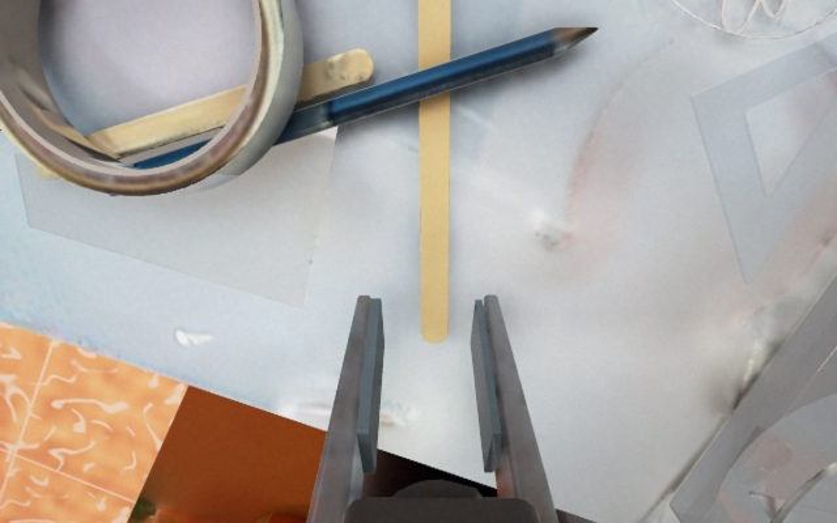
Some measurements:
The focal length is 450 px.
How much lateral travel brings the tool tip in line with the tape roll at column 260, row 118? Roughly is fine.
4cm to the left
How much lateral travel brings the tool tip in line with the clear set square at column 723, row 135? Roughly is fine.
9cm to the right
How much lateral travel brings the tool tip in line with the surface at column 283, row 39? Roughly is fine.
4cm to the left
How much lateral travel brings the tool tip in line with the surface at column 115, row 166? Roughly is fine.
9cm to the left
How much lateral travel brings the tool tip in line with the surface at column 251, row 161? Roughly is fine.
5cm to the left
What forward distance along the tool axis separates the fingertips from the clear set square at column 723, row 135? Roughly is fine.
4cm
